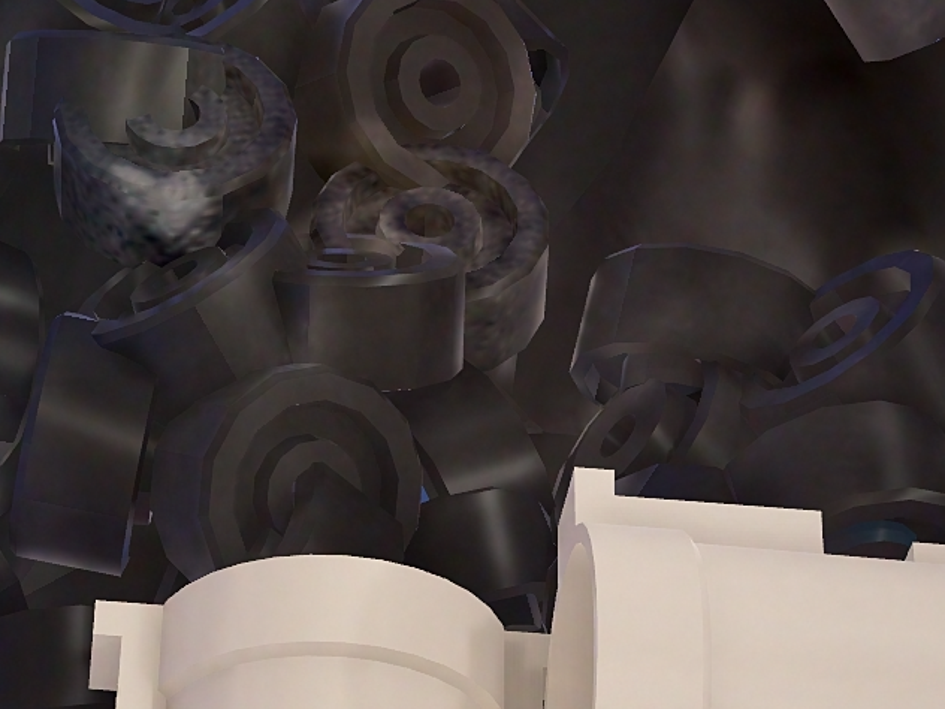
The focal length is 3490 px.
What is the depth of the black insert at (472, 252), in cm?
42.5
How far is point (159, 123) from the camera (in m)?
0.41
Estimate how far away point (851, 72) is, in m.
0.45
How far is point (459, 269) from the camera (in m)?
0.40
